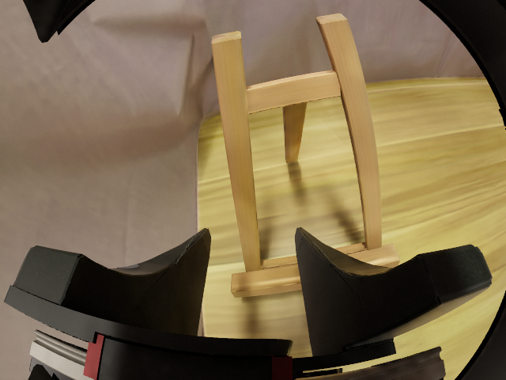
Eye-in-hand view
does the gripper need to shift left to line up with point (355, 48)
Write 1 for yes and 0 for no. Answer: 0
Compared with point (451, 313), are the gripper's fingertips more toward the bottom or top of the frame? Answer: top
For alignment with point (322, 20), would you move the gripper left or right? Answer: right
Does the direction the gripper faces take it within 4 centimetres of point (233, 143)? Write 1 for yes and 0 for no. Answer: 1
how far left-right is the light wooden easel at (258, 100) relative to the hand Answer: 0.4 centimetres to the right
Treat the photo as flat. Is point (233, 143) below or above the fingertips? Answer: above
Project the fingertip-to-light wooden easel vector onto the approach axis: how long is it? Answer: approximately 5.6 centimetres
